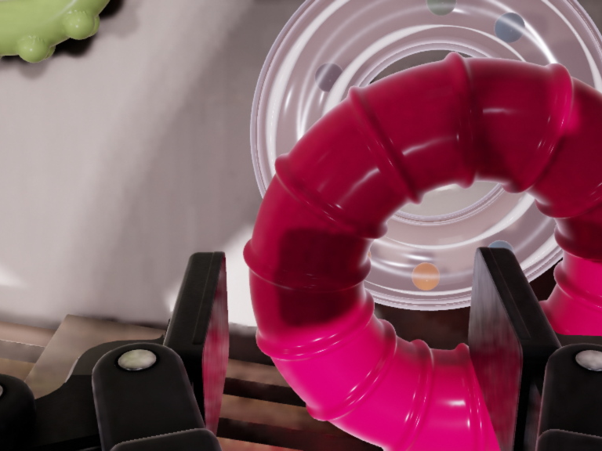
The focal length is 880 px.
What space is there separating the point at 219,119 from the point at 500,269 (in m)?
0.09

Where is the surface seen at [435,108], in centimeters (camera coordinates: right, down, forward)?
(2.5, -2.2, 16.3)

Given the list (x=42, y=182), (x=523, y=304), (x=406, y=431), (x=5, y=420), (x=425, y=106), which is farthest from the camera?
(x=42, y=182)

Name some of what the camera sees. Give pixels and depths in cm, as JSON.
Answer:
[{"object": "red ring", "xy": [583, 167], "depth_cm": 16.7}]

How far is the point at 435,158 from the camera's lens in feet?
0.54

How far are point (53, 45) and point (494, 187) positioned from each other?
11.1 cm

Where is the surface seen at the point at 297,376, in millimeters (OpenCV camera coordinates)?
(-1, 32, 187)

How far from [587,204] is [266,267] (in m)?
0.06

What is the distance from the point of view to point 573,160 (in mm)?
166

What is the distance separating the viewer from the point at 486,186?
0.721 ft

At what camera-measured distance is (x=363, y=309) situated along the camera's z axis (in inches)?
7.32

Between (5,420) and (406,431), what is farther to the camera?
(406,431)

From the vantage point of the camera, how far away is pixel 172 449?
91 millimetres

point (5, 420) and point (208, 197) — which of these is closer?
point (5, 420)

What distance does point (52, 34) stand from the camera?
0.20 m

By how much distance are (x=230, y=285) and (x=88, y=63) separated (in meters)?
0.07

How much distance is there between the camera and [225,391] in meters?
0.23

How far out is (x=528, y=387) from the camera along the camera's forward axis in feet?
0.40
